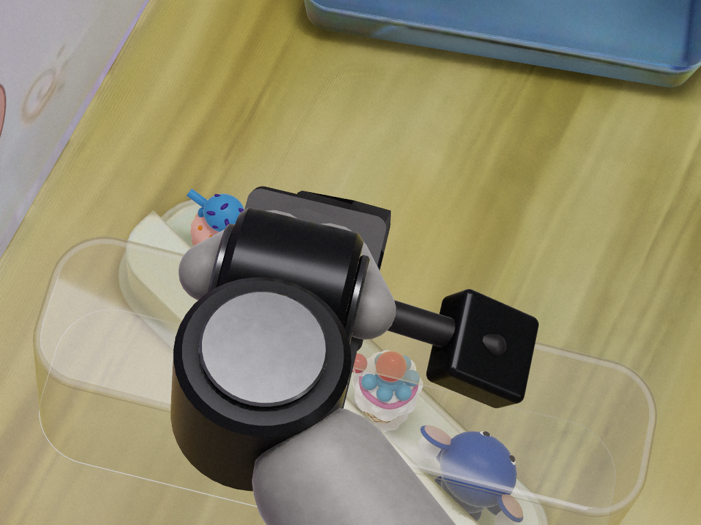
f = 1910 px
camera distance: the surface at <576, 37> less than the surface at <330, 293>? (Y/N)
N
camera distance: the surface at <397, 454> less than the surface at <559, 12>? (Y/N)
Y
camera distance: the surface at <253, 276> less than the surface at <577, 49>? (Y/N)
Y
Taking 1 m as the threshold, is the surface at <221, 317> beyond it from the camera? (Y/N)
N
